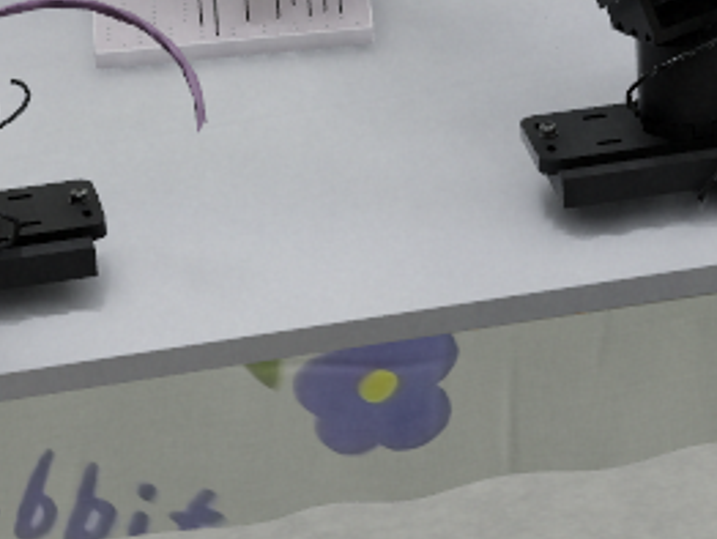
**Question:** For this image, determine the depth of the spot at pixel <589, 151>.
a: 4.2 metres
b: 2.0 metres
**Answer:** a

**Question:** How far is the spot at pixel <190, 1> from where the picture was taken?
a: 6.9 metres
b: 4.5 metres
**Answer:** b

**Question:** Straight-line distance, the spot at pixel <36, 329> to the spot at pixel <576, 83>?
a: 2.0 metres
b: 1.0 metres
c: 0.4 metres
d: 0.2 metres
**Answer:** c

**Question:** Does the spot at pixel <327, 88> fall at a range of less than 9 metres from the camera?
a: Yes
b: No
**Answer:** a

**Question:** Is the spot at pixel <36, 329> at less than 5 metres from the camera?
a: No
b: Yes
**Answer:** b

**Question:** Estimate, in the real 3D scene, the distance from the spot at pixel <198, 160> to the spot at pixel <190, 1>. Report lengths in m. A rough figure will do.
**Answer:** 0.2 metres

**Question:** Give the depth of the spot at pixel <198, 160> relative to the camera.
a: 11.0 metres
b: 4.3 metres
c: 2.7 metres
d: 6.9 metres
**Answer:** b

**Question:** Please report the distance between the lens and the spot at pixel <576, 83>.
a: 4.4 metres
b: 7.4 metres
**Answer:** a

